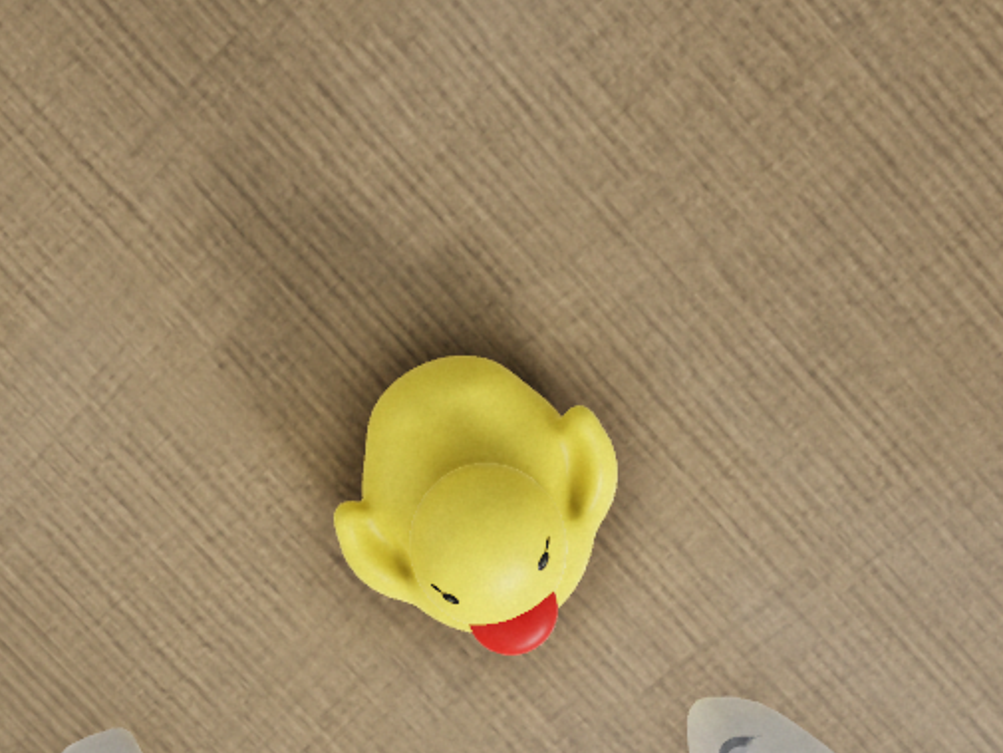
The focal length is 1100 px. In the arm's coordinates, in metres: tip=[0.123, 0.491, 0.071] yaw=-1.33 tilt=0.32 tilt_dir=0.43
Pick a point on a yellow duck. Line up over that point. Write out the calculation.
Yellow duck: at (493, 563)
Going straight down, the gripper lands at: (531, 650)
Gap right in the image ≈ -0.004 m
Gap up in the image ≈ 0.011 m
Image right, in the arm's axes = (cos(yaw), sin(yaw)) = (cos(-1.33), sin(-1.33)) = (0.238, -0.971)
Image up, in the arm's axes = (-sin(yaw), cos(yaw)) = (0.971, 0.238)
Move = gap right · image right + gap up · image up = -0.004 · (0.238, -0.971) + 0.011 · (0.971, 0.238) = (0.010, 0.007) m
New position = tip + move = (0.123, 0.491) + (0.010, 0.007) = (0.133, 0.498) m
Distance to move = √(0.010² + 0.007²) = 0.012 m
Lined up before moving (within 0.02 m)? 0.012 < 0.02, so yes
